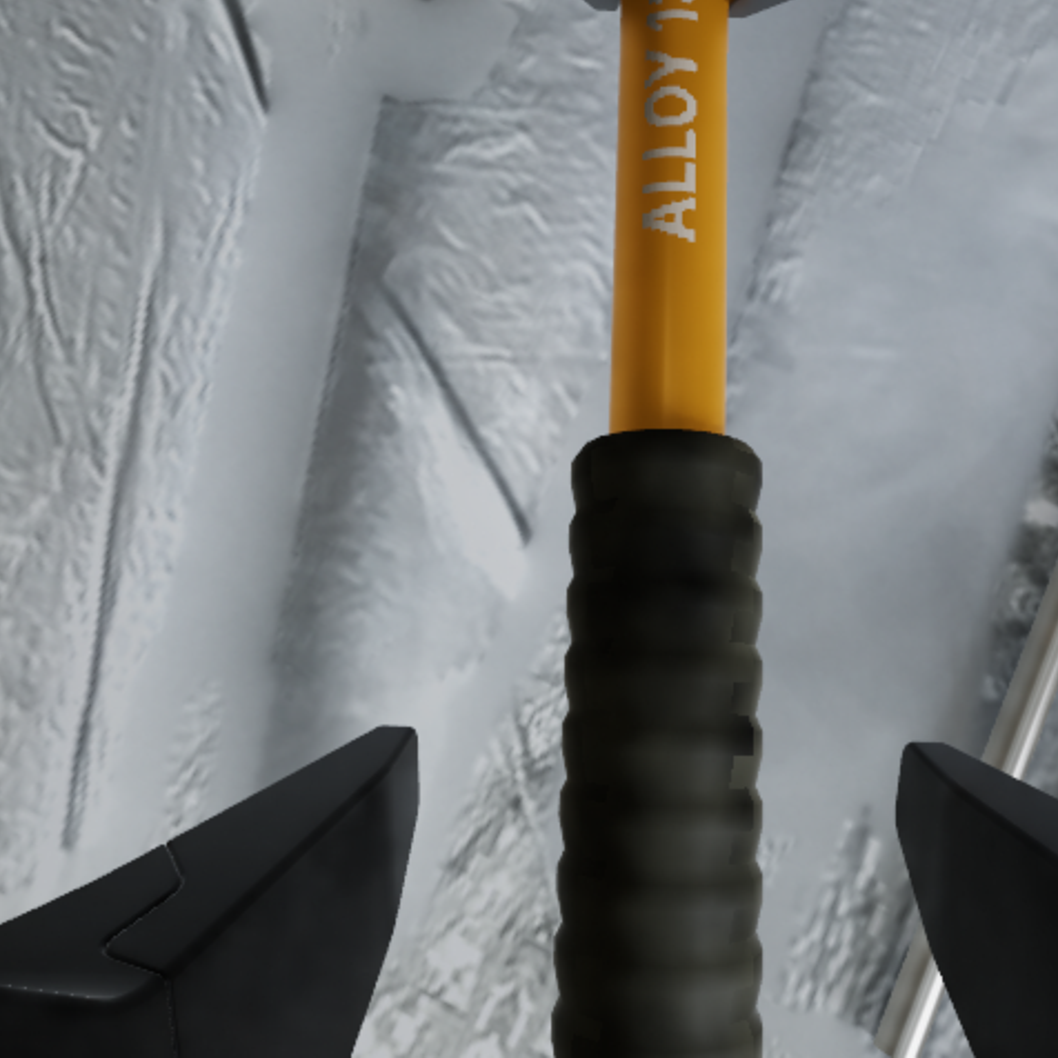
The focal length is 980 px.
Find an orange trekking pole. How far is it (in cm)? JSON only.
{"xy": [627, 850], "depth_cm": 11.7}
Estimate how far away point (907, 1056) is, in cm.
24.5
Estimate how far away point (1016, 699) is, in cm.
26.2
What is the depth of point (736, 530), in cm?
12.6
